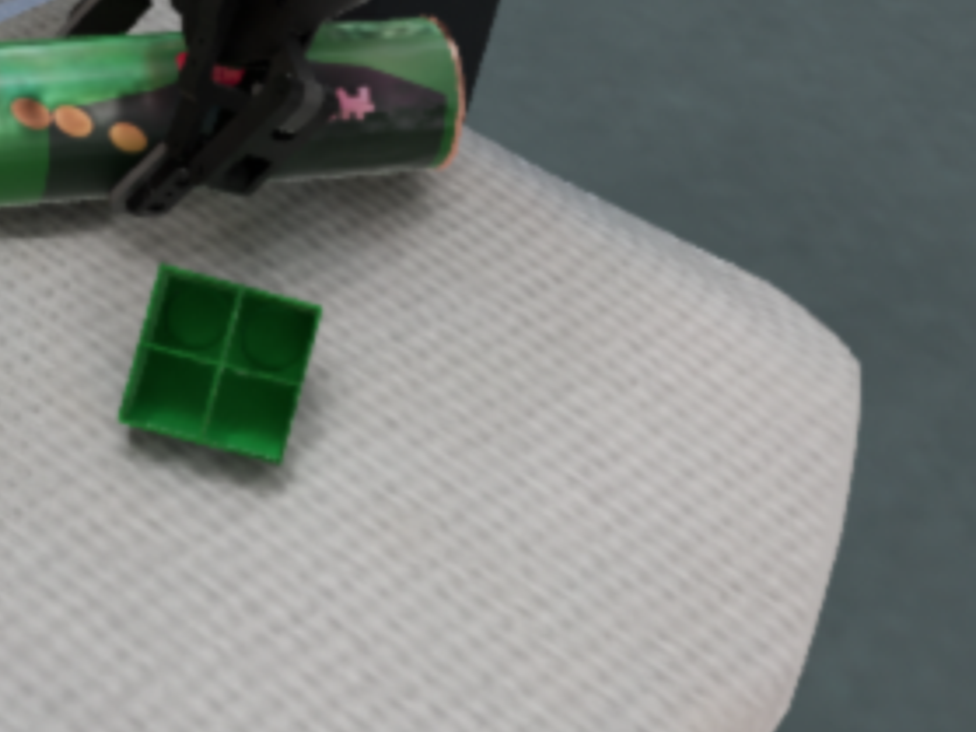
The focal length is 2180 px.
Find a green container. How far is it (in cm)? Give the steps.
Pixel: (215, 337)
Edges: (198, 444), (241, 283)
Apparent size = √((241 − 198)² + (444 − 283)²) = 167 px
True size ≈ 5.9 cm
Distance from the camera = focal length × true size / apparent size = 2180 × 5.9 / 167 = 77.0 cm
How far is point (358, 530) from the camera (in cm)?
77.6
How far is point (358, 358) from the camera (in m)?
0.840
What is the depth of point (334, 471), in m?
0.794
